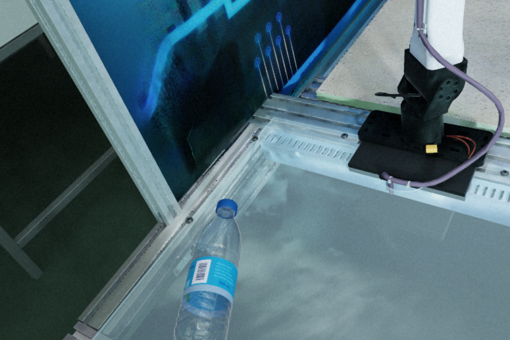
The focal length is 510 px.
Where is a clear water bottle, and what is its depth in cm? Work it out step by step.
Location: (202, 281)
Edge pixels: (187, 276), (235, 288)
Span in pixels = √((235 − 187)² + (288 − 276)²) = 49 px
Physical span ≈ 6.1 cm
Depth = focal length × physical span / span in pixels = 510 × 6.1 / 49 = 63.5 cm
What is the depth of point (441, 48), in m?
0.673
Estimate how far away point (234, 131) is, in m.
0.908
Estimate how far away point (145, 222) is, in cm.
184.4
